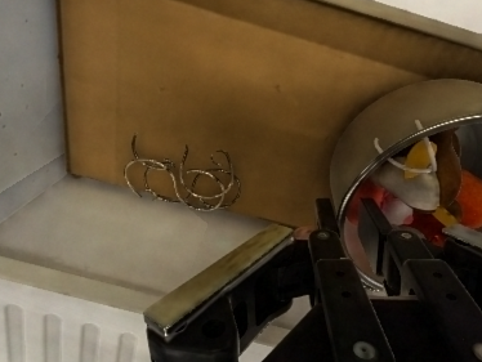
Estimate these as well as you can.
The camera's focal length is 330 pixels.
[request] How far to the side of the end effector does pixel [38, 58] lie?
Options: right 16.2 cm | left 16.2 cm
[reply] left 16.2 cm
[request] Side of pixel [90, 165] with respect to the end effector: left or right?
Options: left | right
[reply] left
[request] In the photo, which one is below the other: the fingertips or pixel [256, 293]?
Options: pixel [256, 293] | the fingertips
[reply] pixel [256, 293]
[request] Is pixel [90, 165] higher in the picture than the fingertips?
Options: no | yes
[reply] yes
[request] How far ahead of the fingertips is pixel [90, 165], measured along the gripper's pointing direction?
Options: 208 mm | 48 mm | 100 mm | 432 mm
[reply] 48 mm
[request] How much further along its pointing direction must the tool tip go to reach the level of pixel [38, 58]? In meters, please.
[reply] 0.015 m
